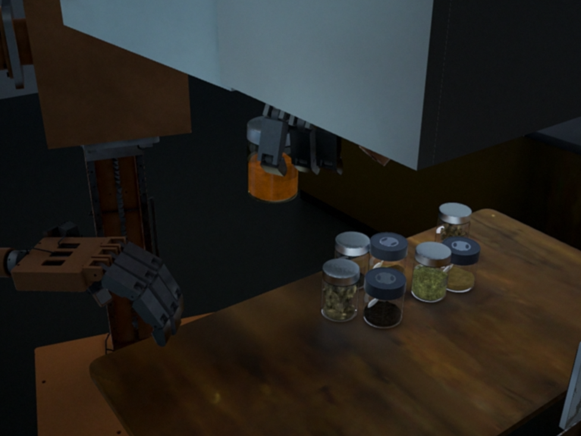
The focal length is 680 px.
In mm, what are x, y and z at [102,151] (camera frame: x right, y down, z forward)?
(-453, -159, 1635)

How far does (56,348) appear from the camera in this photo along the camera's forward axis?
6.689 ft

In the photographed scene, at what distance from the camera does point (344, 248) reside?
154.6 cm

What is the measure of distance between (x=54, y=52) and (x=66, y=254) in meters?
0.409

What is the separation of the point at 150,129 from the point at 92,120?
4.67 inches

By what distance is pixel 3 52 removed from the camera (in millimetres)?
1290

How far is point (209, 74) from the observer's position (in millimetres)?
778

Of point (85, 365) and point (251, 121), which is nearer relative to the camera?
point (251, 121)

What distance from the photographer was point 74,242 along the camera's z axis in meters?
1.163

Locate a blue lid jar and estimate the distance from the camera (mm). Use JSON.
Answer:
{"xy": [377, 314], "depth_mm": 1450}

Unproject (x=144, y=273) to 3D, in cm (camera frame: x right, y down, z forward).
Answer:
(-24.0, 9.2, 111.8)

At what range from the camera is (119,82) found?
136.3 centimetres

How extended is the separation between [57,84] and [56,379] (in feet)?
3.138

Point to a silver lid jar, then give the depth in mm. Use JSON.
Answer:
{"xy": [431, 291], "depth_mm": 1538}

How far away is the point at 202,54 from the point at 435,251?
2.963 ft

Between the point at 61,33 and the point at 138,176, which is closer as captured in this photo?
the point at 61,33

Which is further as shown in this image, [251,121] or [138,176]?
[138,176]

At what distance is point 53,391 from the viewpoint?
1876 millimetres

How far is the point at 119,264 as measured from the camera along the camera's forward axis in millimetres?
1103
